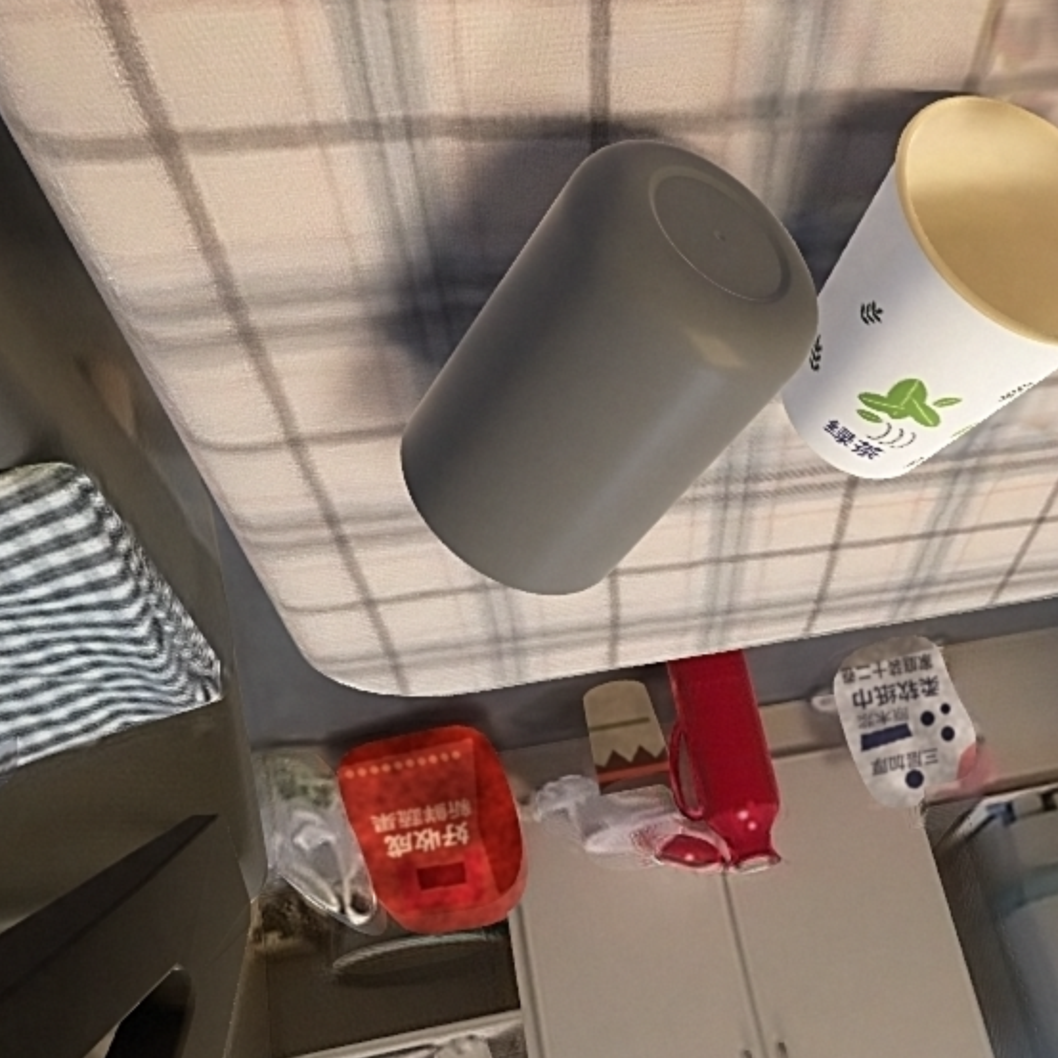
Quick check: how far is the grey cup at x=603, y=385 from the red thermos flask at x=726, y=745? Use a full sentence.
A straight line from the grey cup at x=603, y=385 to the red thermos flask at x=726, y=745 would be 1402 millimeters long.
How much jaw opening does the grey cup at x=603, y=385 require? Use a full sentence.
The grey cup at x=603, y=385 has a width of 68 millimeters.
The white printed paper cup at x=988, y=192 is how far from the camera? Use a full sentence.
The z-distance from the camera to the white printed paper cup at x=988, y=192 is 310 millimeters.
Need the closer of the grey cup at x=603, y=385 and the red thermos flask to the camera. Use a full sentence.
Between the grey cup at x=603, y=385 and the red thermos flask, the lens is nearest to the grey cup.
